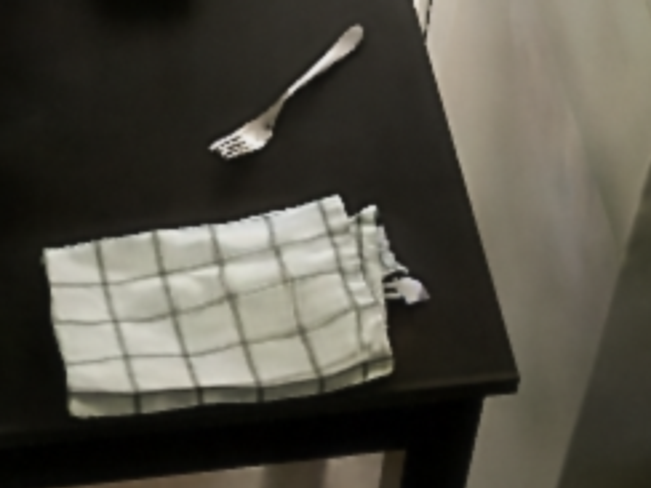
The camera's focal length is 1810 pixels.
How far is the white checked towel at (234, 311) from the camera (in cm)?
121.7
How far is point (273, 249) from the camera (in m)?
1.216
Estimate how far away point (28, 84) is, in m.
1.338
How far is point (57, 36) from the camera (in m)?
1.374
